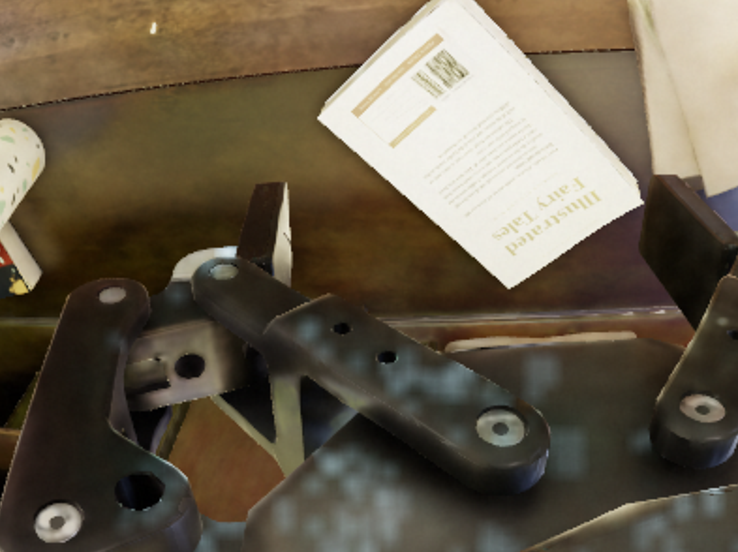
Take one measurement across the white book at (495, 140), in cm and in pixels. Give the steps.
Actual span ≈ 12.8 cm
Edge pixels: (424, 212), (552, 85)
Apparent span = √((552 − 424)² + (212 − 85)²) = 180 px
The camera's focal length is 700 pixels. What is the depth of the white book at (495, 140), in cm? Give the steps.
Depth = focal length × actual span / apparent span = 700 × 12.8 / 180 = 49.8 cm
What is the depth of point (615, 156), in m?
0.475
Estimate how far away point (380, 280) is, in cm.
56.6
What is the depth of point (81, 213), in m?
0.574
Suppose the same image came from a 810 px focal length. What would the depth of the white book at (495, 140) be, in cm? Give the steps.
Depth = focal length × actual span / apparent span = 810 × 12.8 / 180 = 57.6 cm
